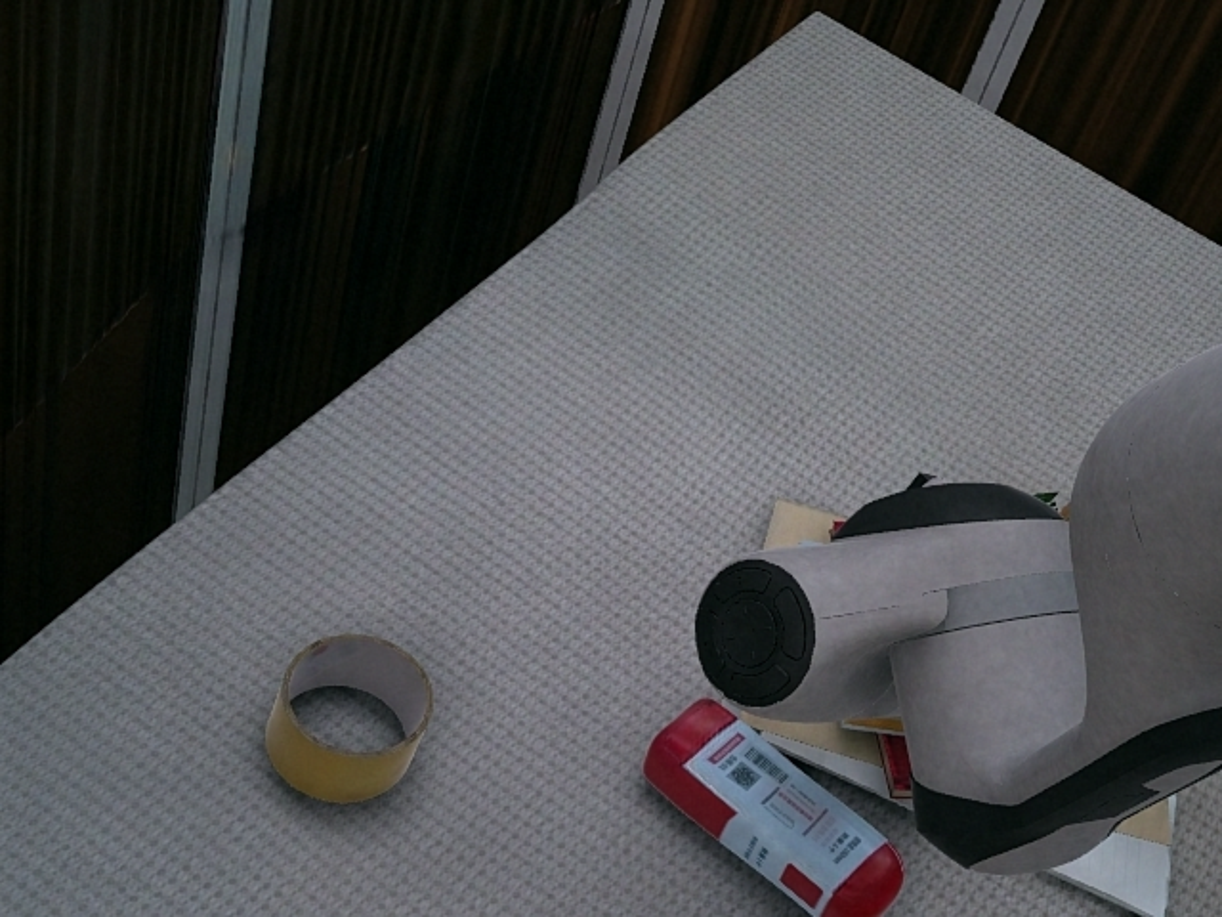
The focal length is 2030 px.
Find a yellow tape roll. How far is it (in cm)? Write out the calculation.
Pixel: (384, 675)
Edge pixels: (314, 796), (381, 639)
Size in the image = √((381 − 314)² + (796 − 639)²) = 171 px
Actual size ≈ 9.5 cm
Depth = focal length × actual size ÷ size in the image = 2030 × 9.5 ÷ 171 = 112.8 cm
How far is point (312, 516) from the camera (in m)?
1.270
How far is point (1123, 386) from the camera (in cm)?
153.6
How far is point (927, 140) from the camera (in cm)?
170.0
